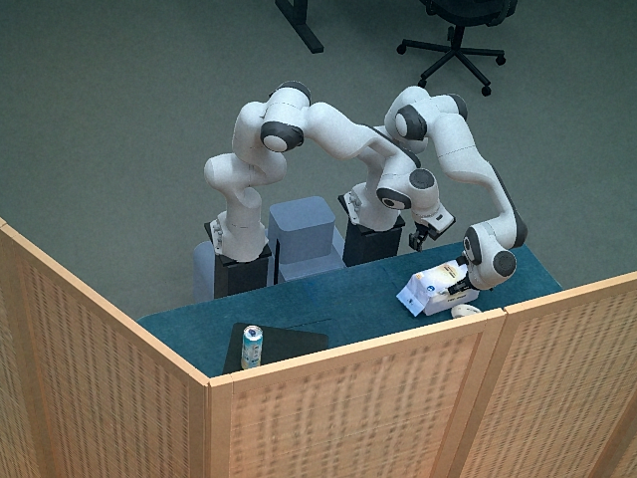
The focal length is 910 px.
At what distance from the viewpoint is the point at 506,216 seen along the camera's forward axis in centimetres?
257.9

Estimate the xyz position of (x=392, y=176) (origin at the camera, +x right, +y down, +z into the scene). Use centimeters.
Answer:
(21.4, -18.0, 264.0)

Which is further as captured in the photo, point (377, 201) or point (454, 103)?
point (377, 201)

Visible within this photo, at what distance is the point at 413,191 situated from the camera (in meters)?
2.585

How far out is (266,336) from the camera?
9.095ft

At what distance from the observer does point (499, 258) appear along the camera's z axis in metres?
2.495

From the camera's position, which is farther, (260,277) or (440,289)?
(260,277)

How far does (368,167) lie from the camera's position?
3004 millimetres

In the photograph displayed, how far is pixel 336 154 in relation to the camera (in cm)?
252.9

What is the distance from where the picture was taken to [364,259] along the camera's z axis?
126.91 inches

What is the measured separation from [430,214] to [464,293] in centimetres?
36.4

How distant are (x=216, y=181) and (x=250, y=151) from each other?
17.7 centimetres

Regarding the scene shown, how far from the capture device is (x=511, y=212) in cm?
257.8

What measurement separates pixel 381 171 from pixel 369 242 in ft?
0.977

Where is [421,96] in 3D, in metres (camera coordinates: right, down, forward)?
(0.305, -0.423, 2.706)

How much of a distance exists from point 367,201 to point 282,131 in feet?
2.382

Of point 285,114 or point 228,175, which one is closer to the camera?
point 285,114
